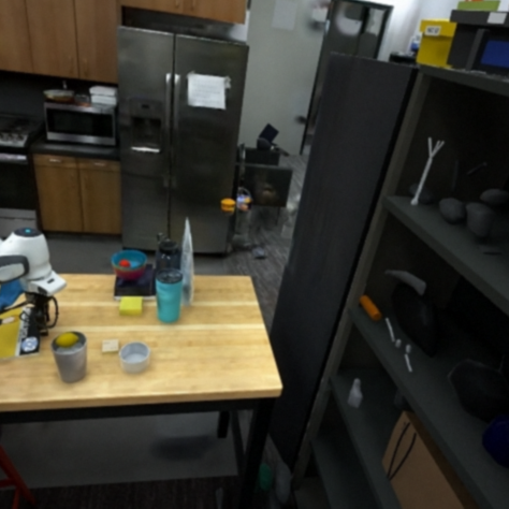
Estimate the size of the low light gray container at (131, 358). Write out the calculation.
True span ≈ 9.8 cm
Edges: (134, 341), (134, 373)
Span in pixels = 373 - 341 = 32 px
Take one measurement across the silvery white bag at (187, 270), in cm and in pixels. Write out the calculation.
True span ≈ 32.9 cm
Edges: (187, 216), (187, 306)
Span in pixels = 306 - 216 = 90 px
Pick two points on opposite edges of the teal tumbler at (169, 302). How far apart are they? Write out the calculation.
True span ≈ 18.8 cm
Edges: (169, 268), (169, 323)
Span in pixels = 323 - 268 = 55 px
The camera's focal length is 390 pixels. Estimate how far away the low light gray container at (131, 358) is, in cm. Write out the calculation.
Distance from the camera = focal length × true span / span in pixels = 390 × 9.8 / 32 = 119.4 cm
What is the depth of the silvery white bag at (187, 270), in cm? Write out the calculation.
Distance from the camera = focal length × true span / span in pixels = 390 × 32.9 / 90 = 142.6 cm
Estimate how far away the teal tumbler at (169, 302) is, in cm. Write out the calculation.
Distance from the camera = focal length × true span / span in pixels = 390 × 18.8 / 55 = 133.3 cm
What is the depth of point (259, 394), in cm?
117.2
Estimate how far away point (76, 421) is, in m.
2.103
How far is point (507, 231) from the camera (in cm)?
108.5
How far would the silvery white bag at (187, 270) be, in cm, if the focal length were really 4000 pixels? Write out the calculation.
Distance from the camera = focal length × true span / span in pixels = 4000 × 32.9 / 90 = 1462.2 cm
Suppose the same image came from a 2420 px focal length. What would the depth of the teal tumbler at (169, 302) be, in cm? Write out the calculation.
Distance from the camera = focal length × true span / span in pixels = 2420 × 18.8 / 55 = 827.2 cm
